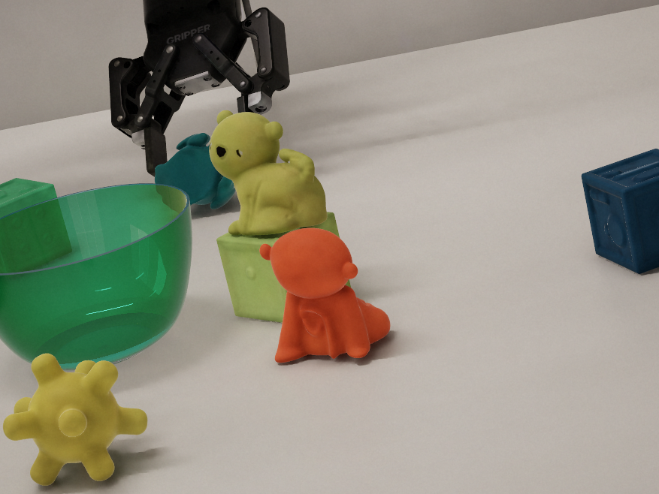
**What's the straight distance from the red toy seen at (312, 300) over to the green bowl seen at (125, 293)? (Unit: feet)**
0.4 ft

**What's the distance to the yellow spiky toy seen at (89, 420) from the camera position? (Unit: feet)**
3.7 ft

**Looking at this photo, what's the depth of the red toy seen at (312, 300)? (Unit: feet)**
4.0 ft

